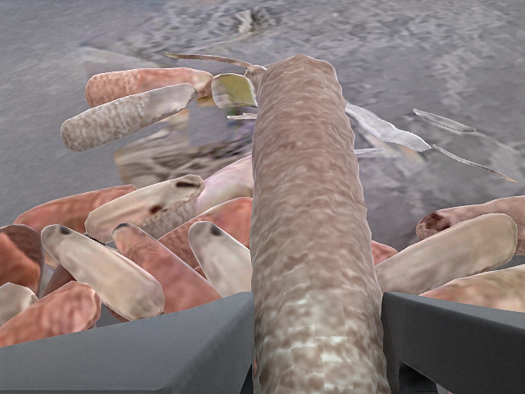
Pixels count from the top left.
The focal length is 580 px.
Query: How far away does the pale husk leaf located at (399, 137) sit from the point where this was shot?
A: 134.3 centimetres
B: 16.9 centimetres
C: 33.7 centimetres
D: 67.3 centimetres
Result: C
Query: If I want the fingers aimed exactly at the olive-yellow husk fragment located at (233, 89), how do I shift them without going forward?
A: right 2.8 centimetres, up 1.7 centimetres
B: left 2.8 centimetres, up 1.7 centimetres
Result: B
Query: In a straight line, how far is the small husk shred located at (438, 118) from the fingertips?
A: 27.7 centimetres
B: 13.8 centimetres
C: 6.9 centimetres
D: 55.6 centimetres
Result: A
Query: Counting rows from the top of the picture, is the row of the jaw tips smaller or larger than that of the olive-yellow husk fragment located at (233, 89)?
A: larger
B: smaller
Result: A
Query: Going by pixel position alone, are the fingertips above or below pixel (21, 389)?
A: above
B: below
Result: A
